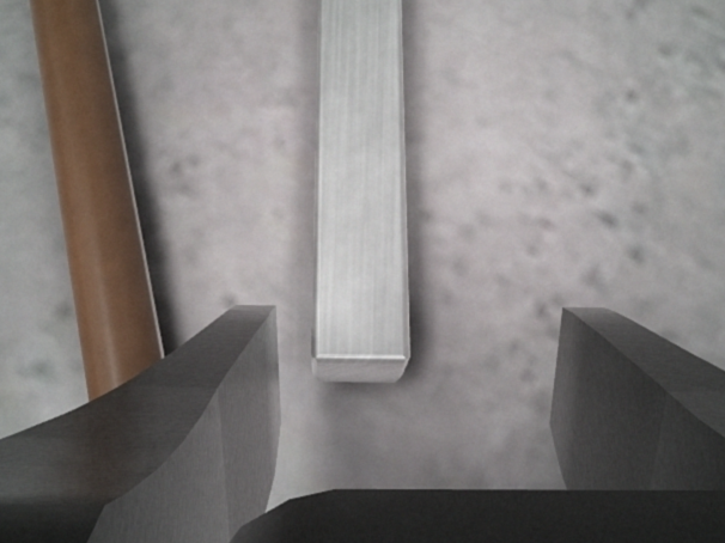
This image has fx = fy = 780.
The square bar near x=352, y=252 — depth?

It's roughly 14.6 centimetres from the lens.

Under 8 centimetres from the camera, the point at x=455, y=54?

No

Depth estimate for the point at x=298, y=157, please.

Estimated at 17.4 centimetres.

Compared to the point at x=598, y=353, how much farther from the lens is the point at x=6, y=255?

That's about 6.5 centimetres.

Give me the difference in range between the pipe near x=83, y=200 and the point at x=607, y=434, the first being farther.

Just about 5.6 centimetres.

